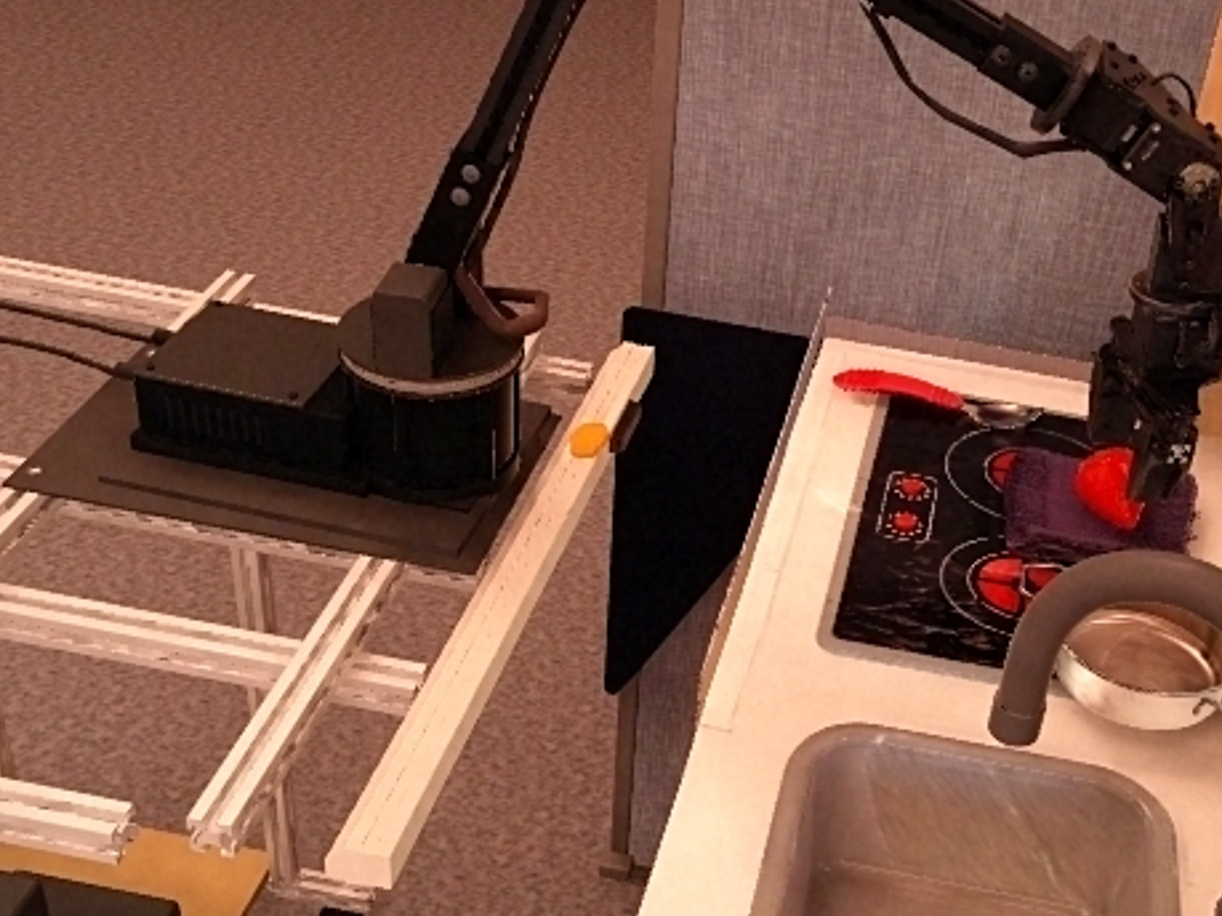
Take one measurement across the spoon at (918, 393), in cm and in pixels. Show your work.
True span ≈ 12.7 cm
Edge pixels: (836, 373), (1030, 420)
Span in pixels = √((1030 - 836)² + (420 - 373)²) = 200 px
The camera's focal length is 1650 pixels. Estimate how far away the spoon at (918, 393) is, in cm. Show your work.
Distance = focal length · true span / span in pixels = 1650 · 12.7 / 200 = 104.8 cm
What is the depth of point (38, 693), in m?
1.652
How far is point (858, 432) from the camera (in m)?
1.020
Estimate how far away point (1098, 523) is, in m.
0.942
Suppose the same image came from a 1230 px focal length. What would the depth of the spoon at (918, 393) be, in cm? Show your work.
Distance = focal length · true span / span in pixels = 1230 · 12.7 / 200 = 78.1 cm
